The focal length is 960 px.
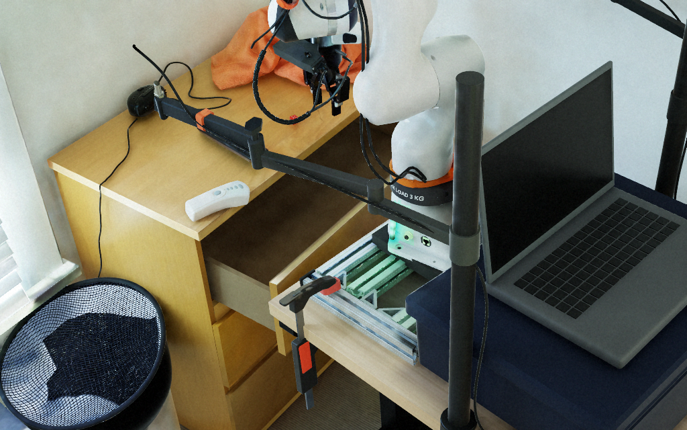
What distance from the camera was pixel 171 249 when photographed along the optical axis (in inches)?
80.90

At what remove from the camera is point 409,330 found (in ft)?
5.534

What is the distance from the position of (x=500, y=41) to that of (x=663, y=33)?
41.0 centimetres

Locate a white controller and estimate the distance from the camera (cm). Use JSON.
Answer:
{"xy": [235, 192], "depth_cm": 198.5}

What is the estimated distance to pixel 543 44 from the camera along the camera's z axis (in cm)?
223.5

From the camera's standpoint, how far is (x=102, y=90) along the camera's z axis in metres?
2.275

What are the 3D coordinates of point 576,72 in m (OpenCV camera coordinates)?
(0.539, -0.330, 2.220)

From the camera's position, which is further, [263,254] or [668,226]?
[263,254]

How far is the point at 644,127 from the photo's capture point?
2.186m

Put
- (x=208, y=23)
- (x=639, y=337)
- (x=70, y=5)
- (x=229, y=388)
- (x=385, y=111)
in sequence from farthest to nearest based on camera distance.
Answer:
(x=208, y=23) > (x=229, y=388) > (x=70, y=5) > (x=385, y=111) > (x=639, y=337)

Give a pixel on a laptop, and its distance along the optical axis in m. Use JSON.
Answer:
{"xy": [559, 207], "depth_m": 1.591}

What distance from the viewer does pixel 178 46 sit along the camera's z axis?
2.433 m

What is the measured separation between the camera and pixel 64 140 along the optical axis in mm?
2228

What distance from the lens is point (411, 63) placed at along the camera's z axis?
62.17 inches

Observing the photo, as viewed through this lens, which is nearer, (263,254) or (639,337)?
(639,337)

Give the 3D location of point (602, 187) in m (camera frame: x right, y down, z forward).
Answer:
(0.451, -0.047, 1.670)

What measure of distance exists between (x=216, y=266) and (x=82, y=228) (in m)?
0.427

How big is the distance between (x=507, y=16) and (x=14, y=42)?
3.641ft

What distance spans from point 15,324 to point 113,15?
0.755 m
